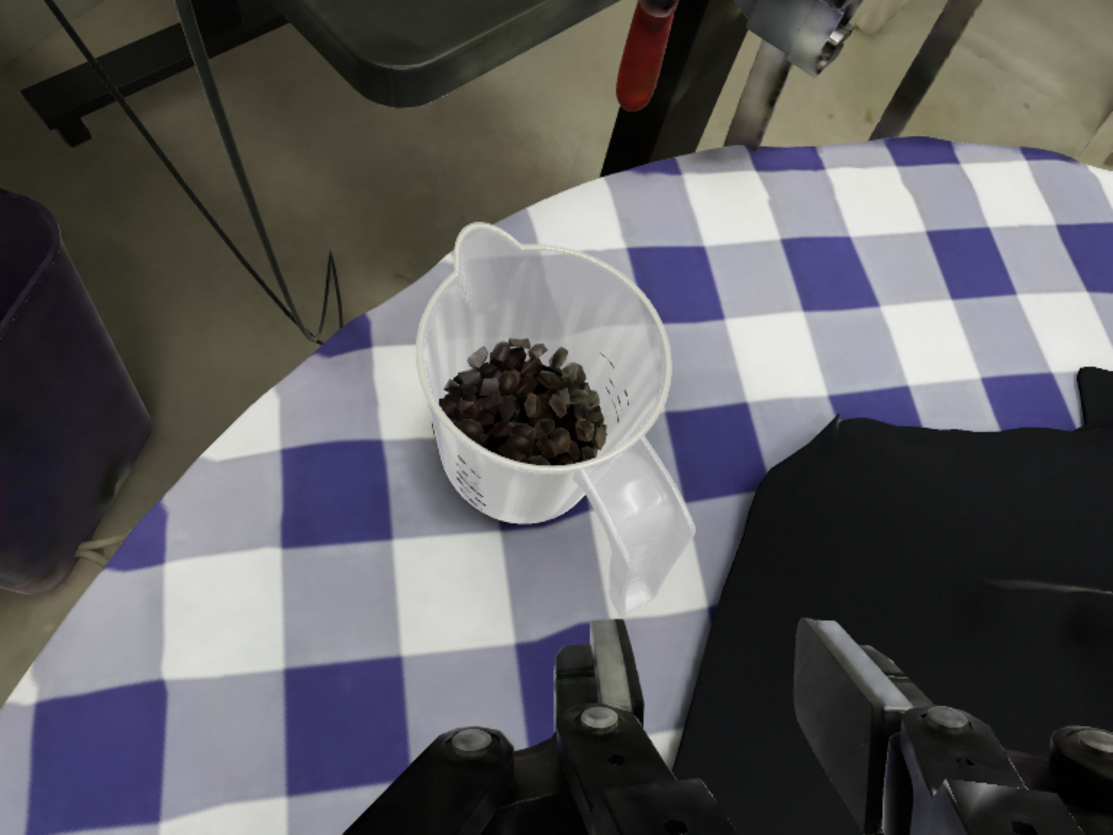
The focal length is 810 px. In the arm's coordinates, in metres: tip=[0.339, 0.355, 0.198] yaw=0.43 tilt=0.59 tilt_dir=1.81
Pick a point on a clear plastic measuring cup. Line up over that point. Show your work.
Clear plastic measuring cup: at (500, 300)
Going straight down, the gripper lands at: (581, 715)
Offset right in the picture ≈ -0.039 m
Offset up in the picture ≈ 0.140 m
Picture right, in the arm's axes = (cos(yaw), sin(yaw)) = (cos(0.43), sin(0.43)) = (0.909, 0.417)
Picture up, in the arm's axes = (-sin(yaw), cos(yaw)) = (-0.417, 0.909)
Move = offset right × picture right + offset up × picture up = -0.039 × (0.909, 0.417) + 0.140 × (-0.417, 0.909) = (-0.094, 0.111) m
Goal = tip + move = (0.339, 0.355) + (-0.094, 0.111) = (0.245, 0.466) m
Distance to move = √((-0.094)² + 0.111²) = 0.145 m
Already lined up (within 0.02 m)? 0.145 ≥ 0.02, so no
